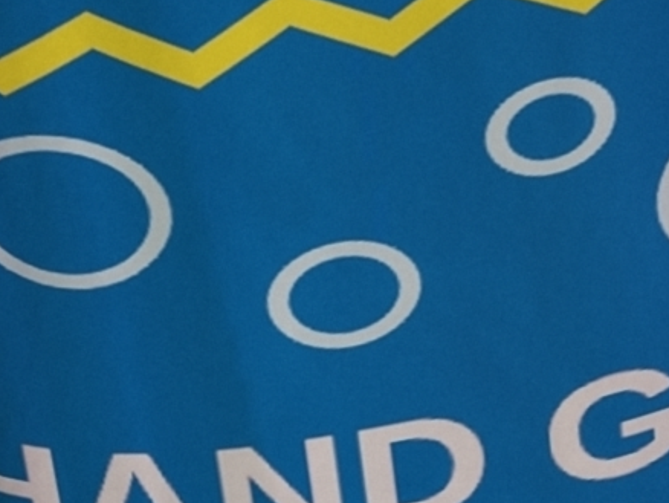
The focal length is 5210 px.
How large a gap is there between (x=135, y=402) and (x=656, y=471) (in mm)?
54

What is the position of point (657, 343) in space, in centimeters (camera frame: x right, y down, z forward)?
(3.2, 0.9, 51.1)

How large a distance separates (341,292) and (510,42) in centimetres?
3.2

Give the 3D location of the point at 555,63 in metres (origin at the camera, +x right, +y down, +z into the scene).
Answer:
(0.020, -0.017, 0.485)

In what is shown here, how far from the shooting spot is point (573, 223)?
49.8cm

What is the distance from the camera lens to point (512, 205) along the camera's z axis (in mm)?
494

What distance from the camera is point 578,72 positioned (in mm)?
486

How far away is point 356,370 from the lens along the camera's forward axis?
1.654 feet

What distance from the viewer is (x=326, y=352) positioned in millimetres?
502

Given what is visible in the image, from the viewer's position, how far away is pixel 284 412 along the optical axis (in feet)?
1.662

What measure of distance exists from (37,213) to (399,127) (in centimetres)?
3.5

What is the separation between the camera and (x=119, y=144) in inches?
19.04

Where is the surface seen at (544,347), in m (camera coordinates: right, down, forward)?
(0.020, 0.009, 0.507)

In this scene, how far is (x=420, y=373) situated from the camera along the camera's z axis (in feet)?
1.660

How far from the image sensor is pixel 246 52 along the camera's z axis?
0.477 meters
